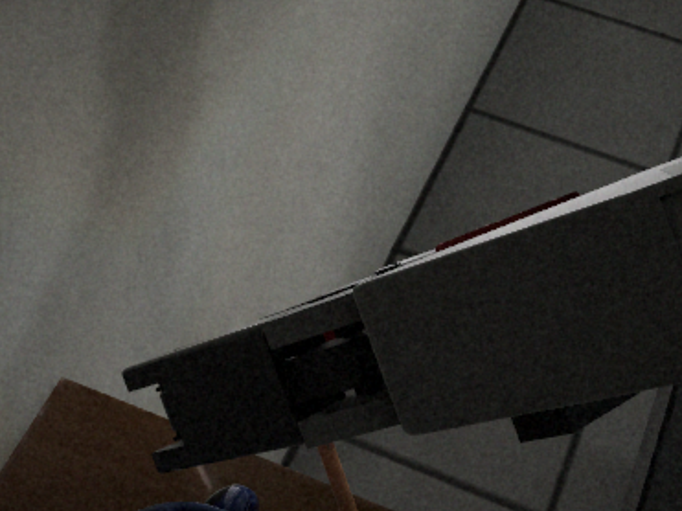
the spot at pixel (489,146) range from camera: 195 centimetres.
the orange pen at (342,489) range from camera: 53 centimetres.
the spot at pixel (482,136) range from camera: 196 centimetres.
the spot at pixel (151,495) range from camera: 69 centimetres.
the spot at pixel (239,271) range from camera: 105 centimetres.
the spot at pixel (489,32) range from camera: 196 centimetres.
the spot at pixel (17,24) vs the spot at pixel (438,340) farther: The spot at pixel (17,24).
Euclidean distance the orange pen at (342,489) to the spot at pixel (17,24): 24 centimetres.
